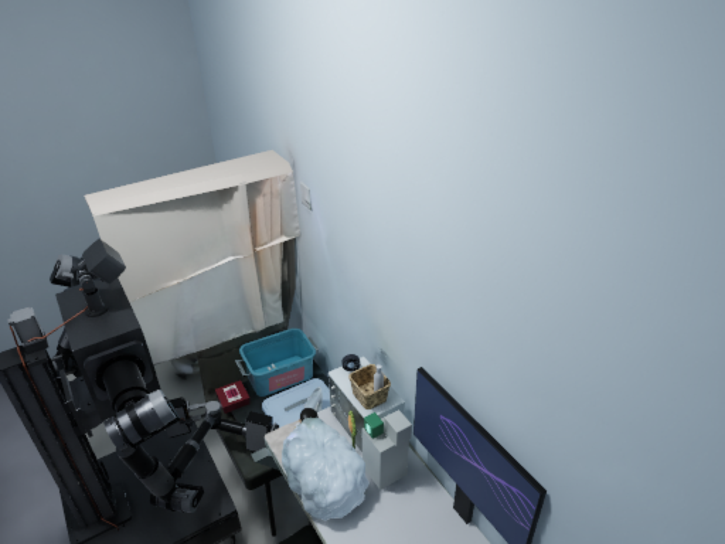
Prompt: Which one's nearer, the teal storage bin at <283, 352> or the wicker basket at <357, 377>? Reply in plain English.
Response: That's the wicker basket.

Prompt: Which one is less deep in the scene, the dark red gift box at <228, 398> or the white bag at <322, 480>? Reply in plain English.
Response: The white bag is nearer the lens.

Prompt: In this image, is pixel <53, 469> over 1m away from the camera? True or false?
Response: true

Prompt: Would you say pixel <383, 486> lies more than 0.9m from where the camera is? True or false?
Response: true

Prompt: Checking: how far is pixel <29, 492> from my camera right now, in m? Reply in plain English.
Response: Its depth is about 2.52m.

